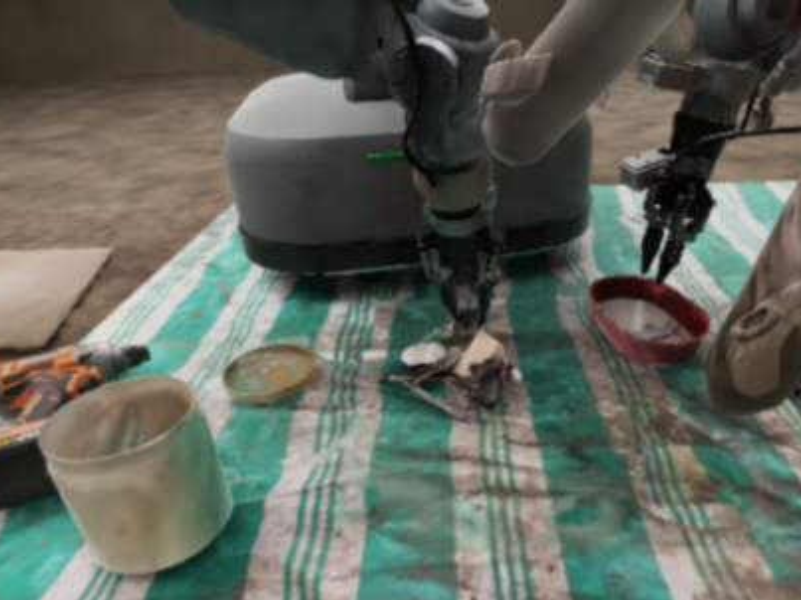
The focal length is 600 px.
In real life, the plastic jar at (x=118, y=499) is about 16cm long.
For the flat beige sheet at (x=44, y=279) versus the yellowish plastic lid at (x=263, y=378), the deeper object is the flat beige sheet.
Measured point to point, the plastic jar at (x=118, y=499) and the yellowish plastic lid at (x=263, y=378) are 29cm apart.
